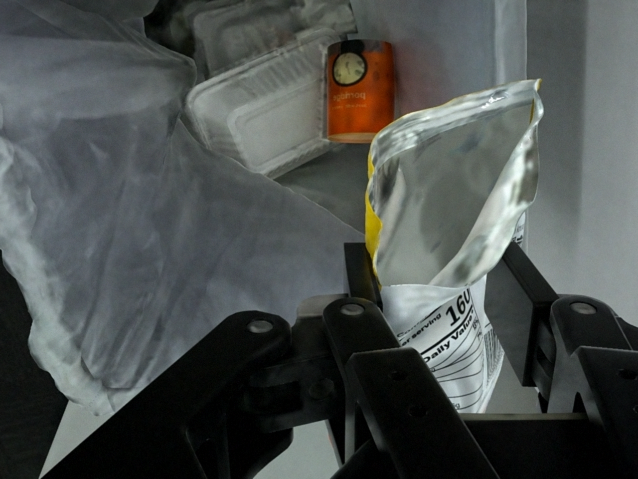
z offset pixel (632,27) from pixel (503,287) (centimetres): 27.7
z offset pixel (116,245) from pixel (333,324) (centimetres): 37.9
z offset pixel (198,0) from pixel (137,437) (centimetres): 78.9
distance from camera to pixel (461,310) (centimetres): 18.6
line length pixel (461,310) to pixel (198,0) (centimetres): 80.9
